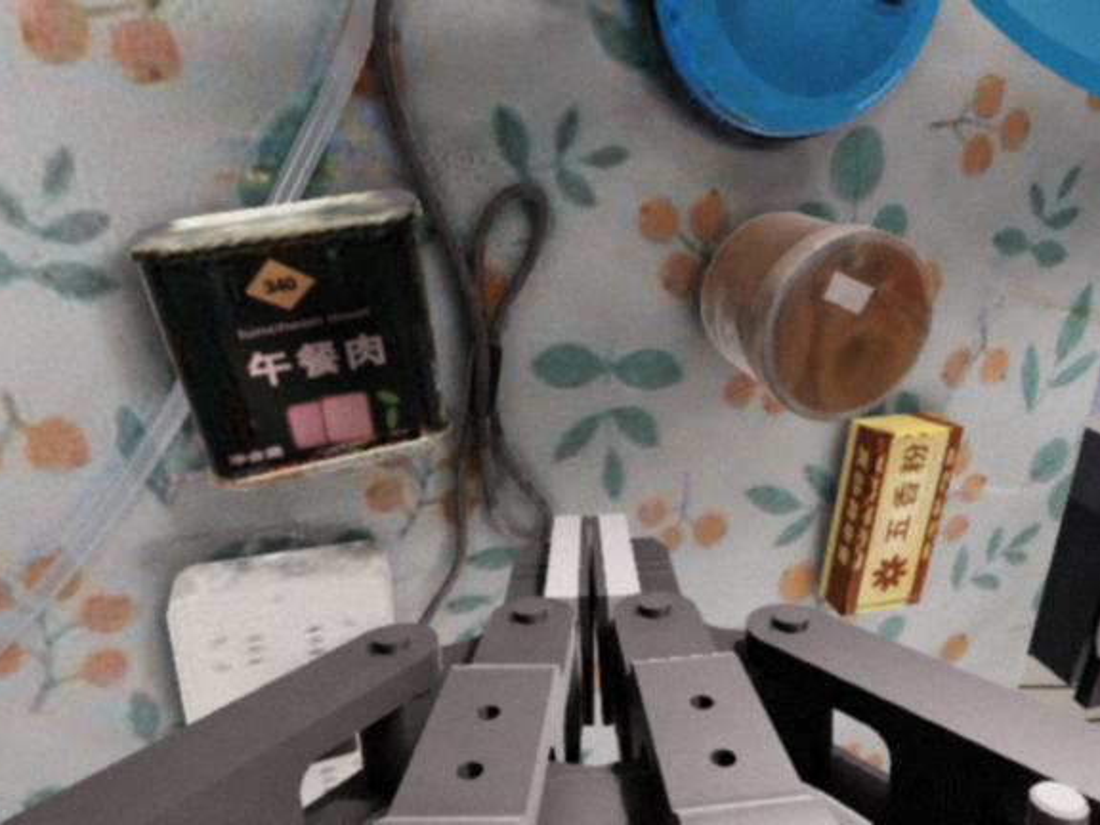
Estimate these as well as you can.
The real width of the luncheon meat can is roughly 3.5 in.
